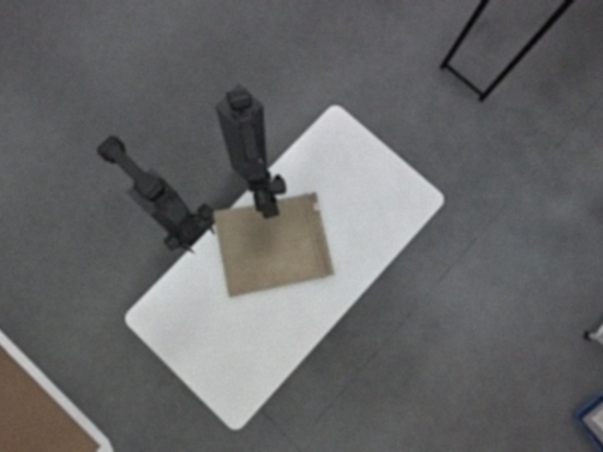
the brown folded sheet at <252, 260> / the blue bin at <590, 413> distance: 1.97 metres
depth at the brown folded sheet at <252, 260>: 1.98 metres
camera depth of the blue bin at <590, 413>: 2.68 metres
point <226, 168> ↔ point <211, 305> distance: 1.13 metres
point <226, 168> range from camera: 2.89 metres
